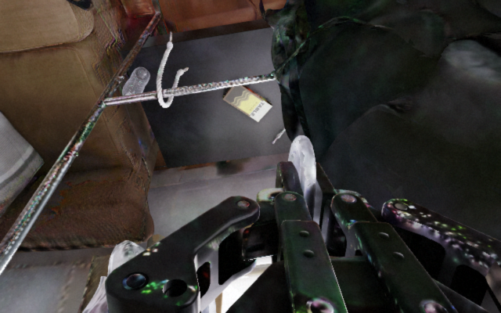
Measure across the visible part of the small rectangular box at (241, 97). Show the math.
True size ≈ 17.9 cm
Edges: (228, 89), (266, 113)
Size in pixels = √((266 − 228)² + (113 − 89)²) = 45 px
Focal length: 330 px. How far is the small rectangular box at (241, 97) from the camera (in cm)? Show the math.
Distance = focal length × true size ÷ size in pixels = 330 × 17.9 ÷ 45 = 131.3 cm
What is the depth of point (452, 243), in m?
0.107
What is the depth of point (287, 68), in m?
0.794
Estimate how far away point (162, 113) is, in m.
1.349
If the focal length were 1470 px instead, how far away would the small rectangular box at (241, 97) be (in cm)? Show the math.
Distance = focal length × true size ÷ size in pixels = 1470 × 17.9 ÷ 45 = 584.7 cm
